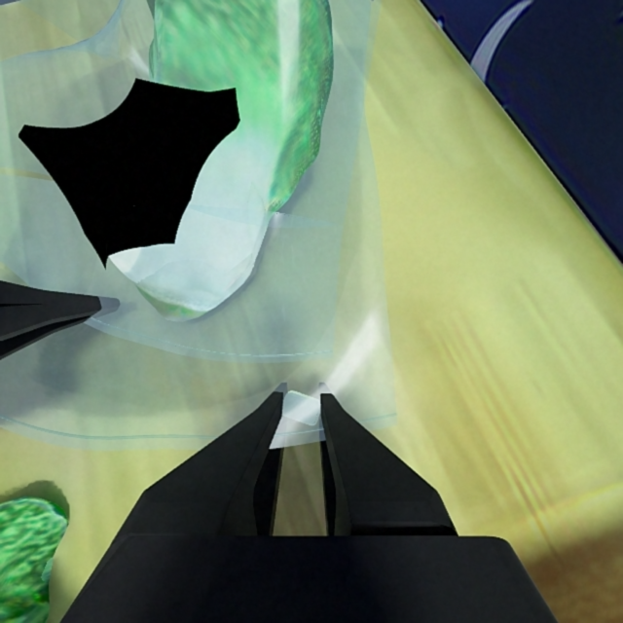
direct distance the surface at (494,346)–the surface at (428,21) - 325 mm.
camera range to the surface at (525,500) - 136 mm.
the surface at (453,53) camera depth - 220 mm.
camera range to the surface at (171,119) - 13 mm.
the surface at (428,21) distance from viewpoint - 230 mm.
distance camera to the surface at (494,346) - 157 mm.
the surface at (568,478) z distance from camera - 139 mm.
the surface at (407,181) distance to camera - 187 mm.
